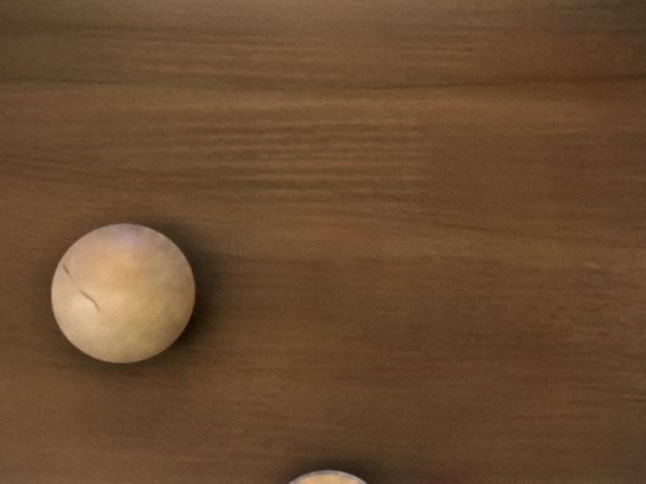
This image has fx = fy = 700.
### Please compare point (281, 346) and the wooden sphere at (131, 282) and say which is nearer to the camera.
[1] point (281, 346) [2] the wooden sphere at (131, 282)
2

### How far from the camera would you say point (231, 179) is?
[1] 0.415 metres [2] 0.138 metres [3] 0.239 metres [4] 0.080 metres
3

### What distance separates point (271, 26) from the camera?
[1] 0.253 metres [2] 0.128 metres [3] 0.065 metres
1

